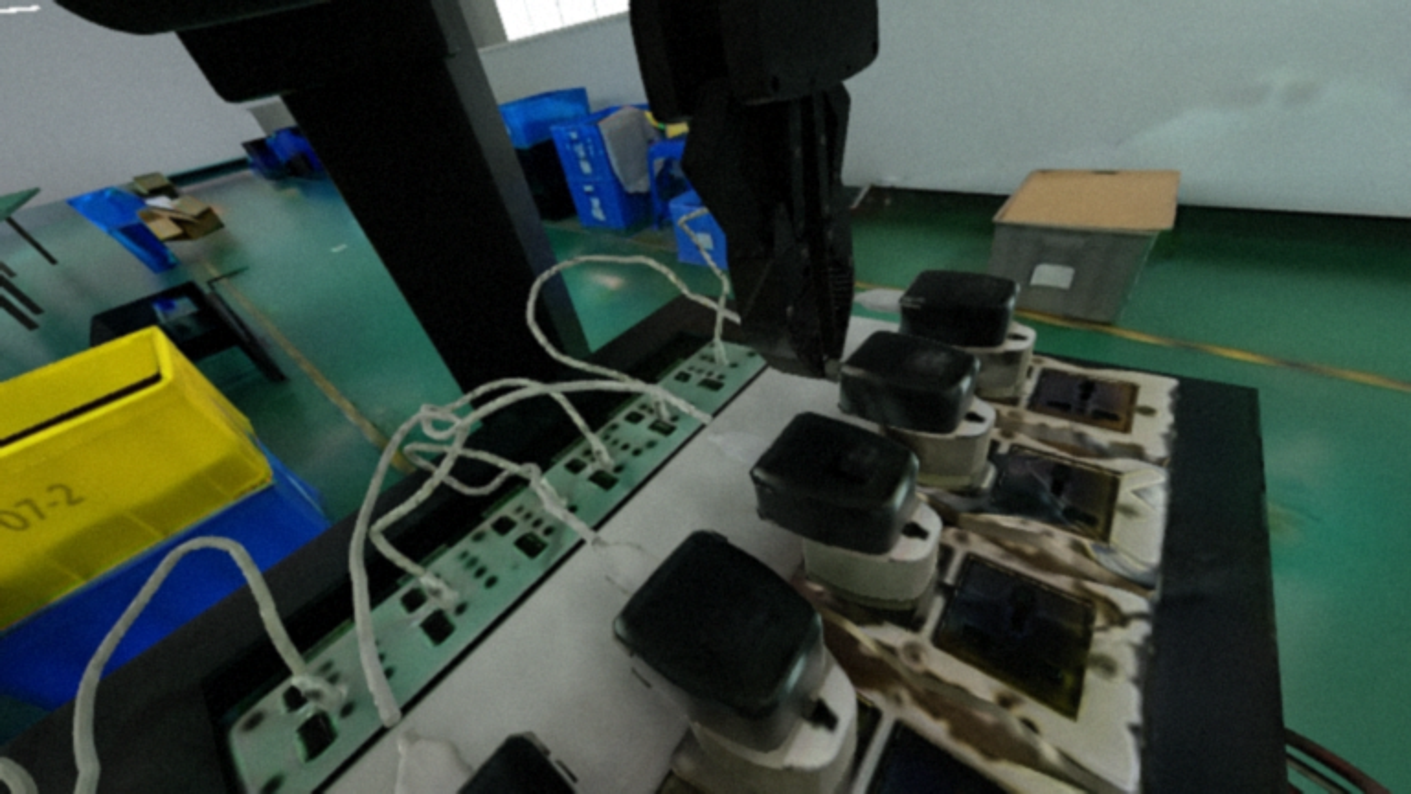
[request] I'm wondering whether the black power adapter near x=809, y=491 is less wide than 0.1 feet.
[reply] no
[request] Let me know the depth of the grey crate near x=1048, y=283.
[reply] approximately 5.1 feet
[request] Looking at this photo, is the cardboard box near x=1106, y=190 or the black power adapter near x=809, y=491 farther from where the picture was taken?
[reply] the cardboard box
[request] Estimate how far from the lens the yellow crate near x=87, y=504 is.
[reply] approximately 3.0 feet
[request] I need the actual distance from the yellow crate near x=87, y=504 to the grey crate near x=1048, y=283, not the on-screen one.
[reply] approximately 8.0 feet
